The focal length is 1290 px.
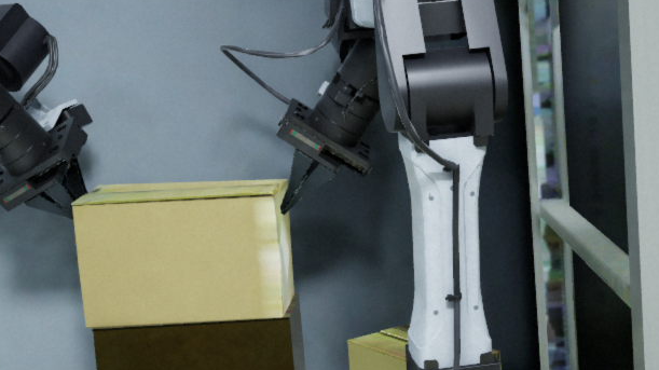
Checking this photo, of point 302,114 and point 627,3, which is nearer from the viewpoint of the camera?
point 627,3

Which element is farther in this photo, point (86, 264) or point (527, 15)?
point (527, 15)

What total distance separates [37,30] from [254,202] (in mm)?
278

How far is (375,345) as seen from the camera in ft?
4.240

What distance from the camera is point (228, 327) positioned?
4.297 ft

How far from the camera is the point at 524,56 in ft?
4.626

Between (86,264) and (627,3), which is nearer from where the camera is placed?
(627,3)

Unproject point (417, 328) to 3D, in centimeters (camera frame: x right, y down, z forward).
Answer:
(7.3, 11.9, 107.2)

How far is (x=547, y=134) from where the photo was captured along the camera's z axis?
1450 millimetres

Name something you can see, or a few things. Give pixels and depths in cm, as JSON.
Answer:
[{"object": "cardboard box", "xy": [145, 234], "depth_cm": 130.0}]

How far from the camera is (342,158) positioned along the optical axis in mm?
1288

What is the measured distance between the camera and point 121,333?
4.326 feet

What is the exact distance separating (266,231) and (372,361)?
167 millimetres

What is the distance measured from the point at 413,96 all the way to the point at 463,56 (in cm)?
5.3

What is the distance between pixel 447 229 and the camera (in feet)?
3.384

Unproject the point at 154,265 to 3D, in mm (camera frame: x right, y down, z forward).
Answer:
(-176, 82, 1305)

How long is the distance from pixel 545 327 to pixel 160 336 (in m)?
0.439

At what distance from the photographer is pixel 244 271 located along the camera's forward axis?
1297 millimetres
